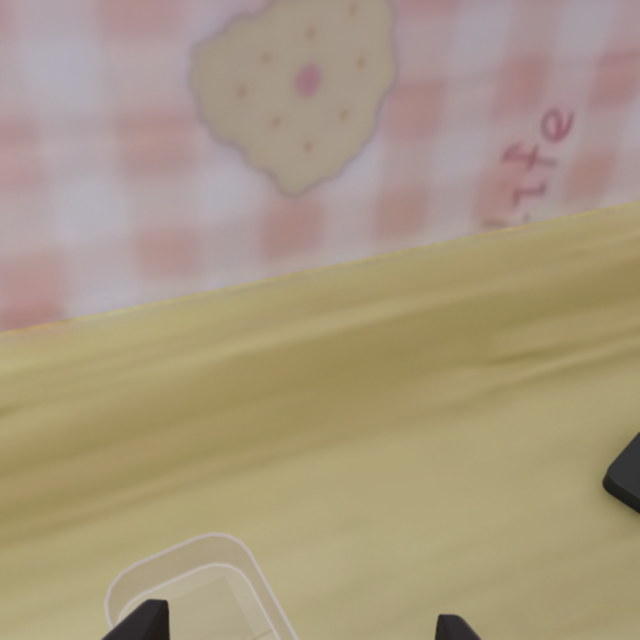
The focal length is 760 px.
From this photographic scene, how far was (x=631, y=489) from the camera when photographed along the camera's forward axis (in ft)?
0.72

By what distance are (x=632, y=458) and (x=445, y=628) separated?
0.15m

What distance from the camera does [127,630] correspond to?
0.09 metres

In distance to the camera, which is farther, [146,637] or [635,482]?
[635,482]

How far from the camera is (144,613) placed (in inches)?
3.78

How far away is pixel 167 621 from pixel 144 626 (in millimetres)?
11

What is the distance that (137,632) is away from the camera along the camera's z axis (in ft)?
0.30

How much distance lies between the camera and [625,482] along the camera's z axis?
220 mm

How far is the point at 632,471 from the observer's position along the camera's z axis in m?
0.22

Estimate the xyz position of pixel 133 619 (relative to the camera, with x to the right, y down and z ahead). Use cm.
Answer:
(-2.3, 3.7, 9.4)

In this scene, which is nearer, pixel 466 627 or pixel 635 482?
pixel 466 627

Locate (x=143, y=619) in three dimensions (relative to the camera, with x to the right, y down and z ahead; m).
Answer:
(-0.022, 0.037, 0.094)

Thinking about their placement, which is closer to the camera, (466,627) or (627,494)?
(466,627)

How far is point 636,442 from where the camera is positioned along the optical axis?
232 mm

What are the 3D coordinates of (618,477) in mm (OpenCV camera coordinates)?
(87, 46, 221)

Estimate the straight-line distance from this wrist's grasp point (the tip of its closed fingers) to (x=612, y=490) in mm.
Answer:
147

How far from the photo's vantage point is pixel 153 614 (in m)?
0.10

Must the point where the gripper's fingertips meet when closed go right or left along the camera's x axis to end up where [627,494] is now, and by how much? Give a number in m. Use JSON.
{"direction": "right", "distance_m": 0.091}

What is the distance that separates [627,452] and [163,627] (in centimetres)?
17.2

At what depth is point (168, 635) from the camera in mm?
104

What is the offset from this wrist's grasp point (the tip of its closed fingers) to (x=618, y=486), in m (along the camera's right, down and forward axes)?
(0.089, 0.004, 0.115)
